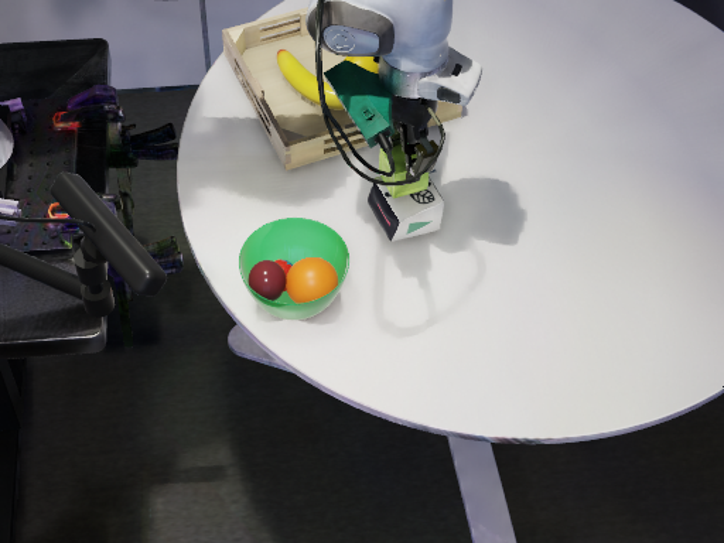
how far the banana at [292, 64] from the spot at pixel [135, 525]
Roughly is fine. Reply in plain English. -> My estimate is 3ft.
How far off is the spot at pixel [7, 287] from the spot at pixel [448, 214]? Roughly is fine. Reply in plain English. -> The distance is about 2ft.
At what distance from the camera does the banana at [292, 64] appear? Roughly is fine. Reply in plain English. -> Around 7ft.
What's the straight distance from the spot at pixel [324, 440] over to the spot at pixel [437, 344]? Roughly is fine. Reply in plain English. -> Roughly 3ft.
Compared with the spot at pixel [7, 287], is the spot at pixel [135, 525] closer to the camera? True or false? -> false
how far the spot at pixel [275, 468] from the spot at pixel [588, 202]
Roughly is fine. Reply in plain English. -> Around 3ft, point to point.
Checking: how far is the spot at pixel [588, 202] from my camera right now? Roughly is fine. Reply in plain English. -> 6ft, roughly.
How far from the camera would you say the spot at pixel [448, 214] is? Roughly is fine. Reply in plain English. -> The spot at pixel [448, 214] sits about 6ft away.
